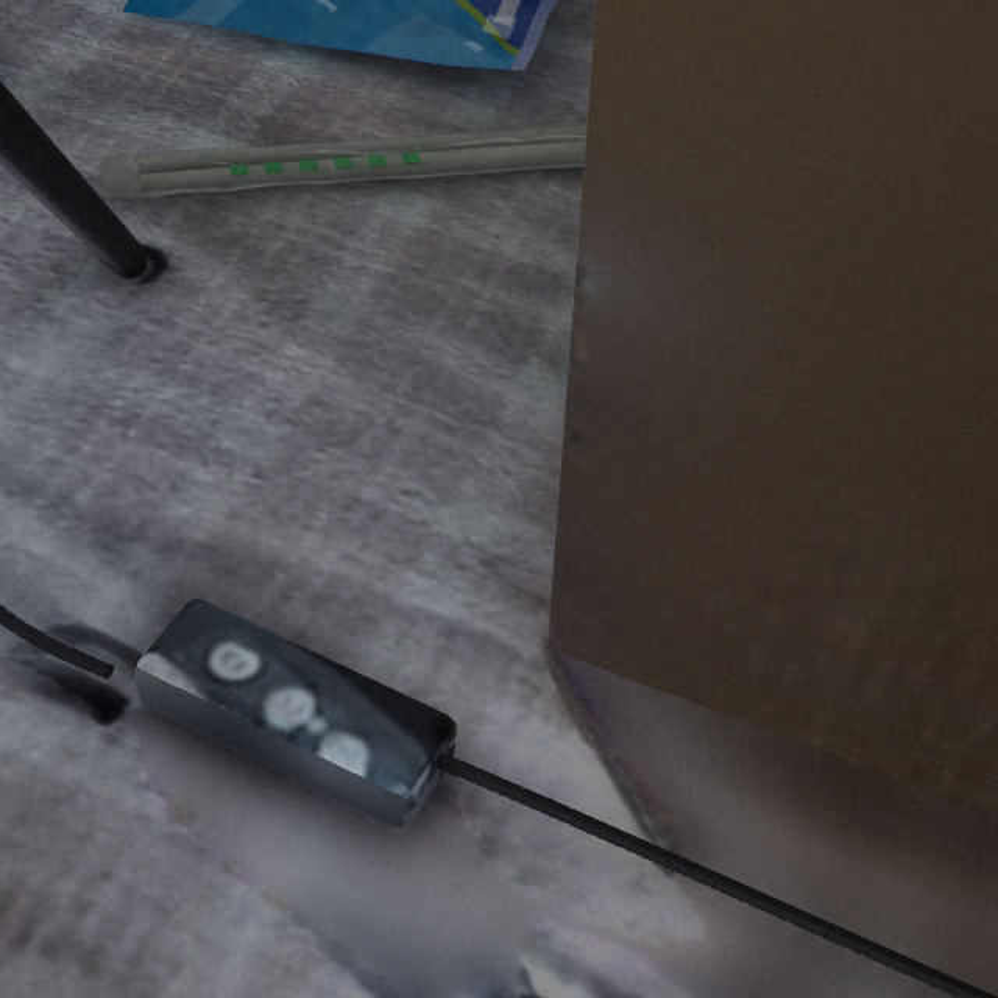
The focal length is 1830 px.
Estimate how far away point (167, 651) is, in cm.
31.3
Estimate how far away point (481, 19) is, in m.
0.461
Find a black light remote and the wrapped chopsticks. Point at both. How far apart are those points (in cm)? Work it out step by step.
Black light remote: pixel (256, 713), depth ≈ 30.6 cm
Wrapped chopsticks: pixel (357, 162), depth ≈ 42.3 cm
Difference across the image ≈ 11.4 cm
Depth difference = 42.3 − 30.6 = 11.7 cm
Straight-line distance = √(difference across the image² + depth difference²) = √(11.4² + 11.7²) = 16.3 cm
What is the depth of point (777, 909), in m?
0.293
